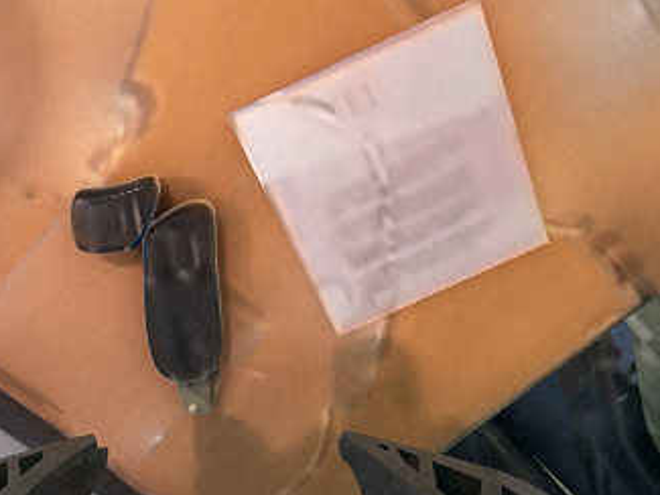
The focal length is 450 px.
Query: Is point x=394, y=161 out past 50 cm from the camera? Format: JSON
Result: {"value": false}
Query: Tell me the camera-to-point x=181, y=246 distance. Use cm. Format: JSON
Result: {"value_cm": 16.8}
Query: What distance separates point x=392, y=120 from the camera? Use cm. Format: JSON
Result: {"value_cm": 18.9}
